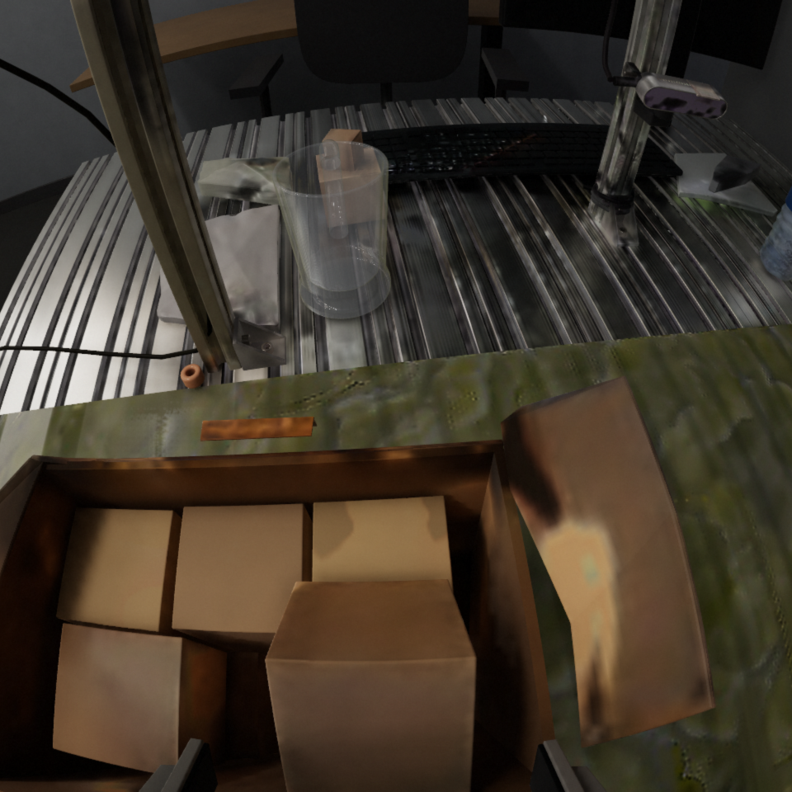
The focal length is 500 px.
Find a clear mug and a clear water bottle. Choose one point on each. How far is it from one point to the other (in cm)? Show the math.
Clear mug: pixel (327, 215), depth ≈ 32.6 cm
Clear water bottle: pixel (783, 249), depth ≈ 40.5 cm
Offset in the image plane ≈ 48.6 cm
Depth offset = 40.5 − 32.6 = 7.9 cm
Straight-line distance = √(offset in the image plane² + depth offset²) = √(48.6² + 7.9²) = 49.2 cm
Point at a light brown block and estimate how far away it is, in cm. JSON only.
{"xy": [364, 648], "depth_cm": 12.6}
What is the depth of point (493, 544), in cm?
19.9
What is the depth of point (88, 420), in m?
0.37
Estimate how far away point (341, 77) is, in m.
1.18
